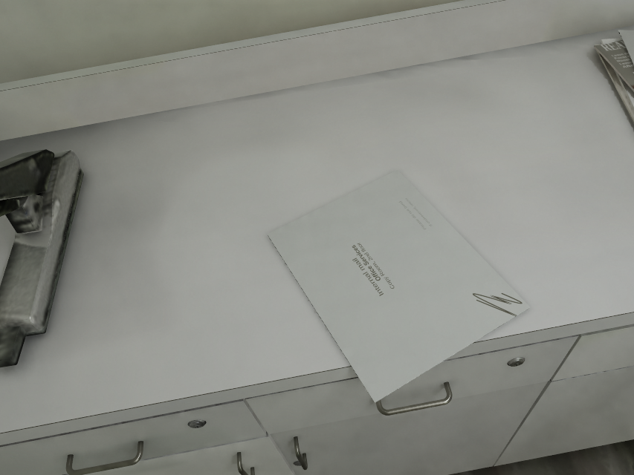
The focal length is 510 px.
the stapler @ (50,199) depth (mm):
778
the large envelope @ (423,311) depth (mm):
655
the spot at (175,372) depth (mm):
647
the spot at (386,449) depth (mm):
966
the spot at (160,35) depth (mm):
889
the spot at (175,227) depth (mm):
798
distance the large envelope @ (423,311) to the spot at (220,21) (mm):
609
